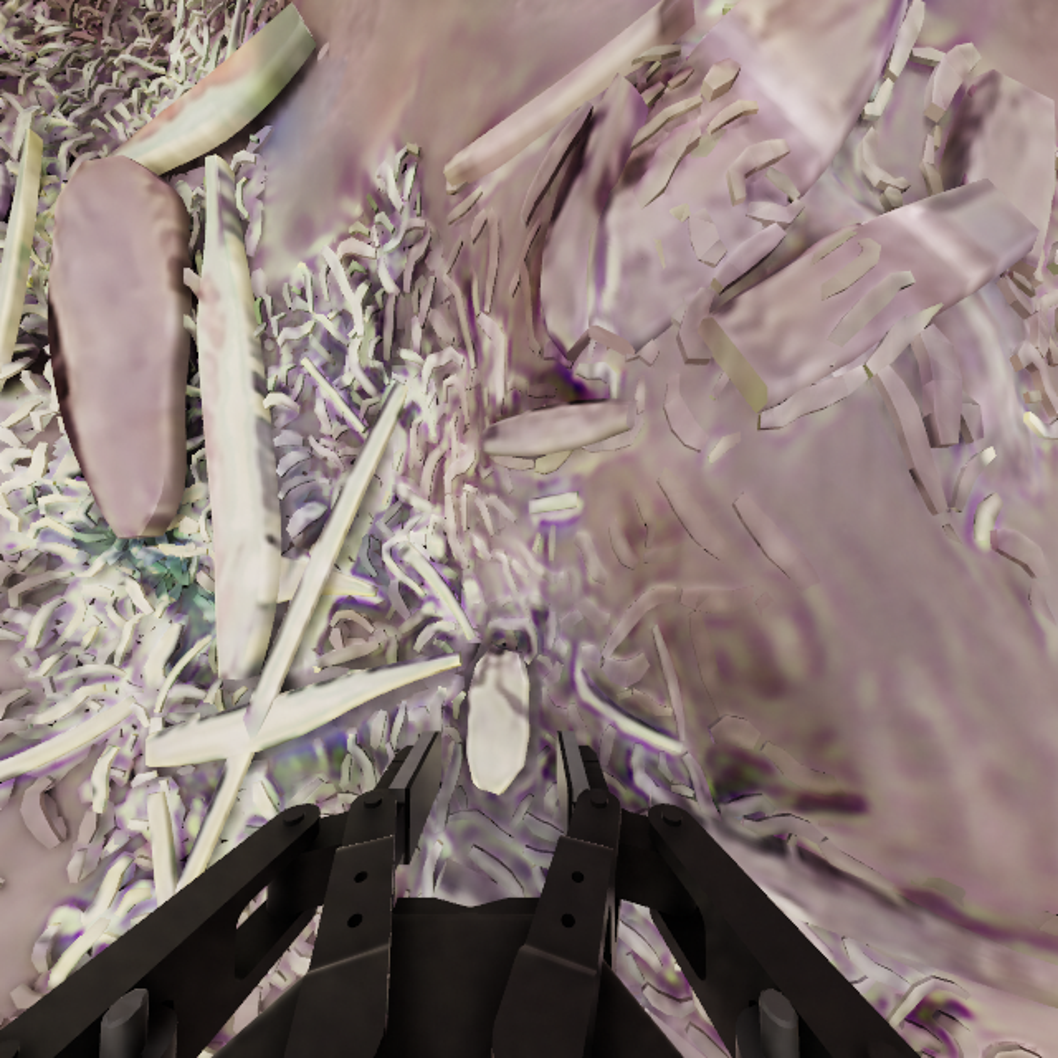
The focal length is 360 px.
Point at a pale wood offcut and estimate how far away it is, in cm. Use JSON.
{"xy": [238, 384], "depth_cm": 18.2}
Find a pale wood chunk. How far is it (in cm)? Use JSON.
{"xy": [495, 752], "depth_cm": 16.5}
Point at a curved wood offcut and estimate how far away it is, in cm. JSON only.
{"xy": [288, 30], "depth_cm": 17.6}
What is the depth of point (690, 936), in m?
0.085
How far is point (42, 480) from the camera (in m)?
0.185
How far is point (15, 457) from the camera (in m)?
0.183
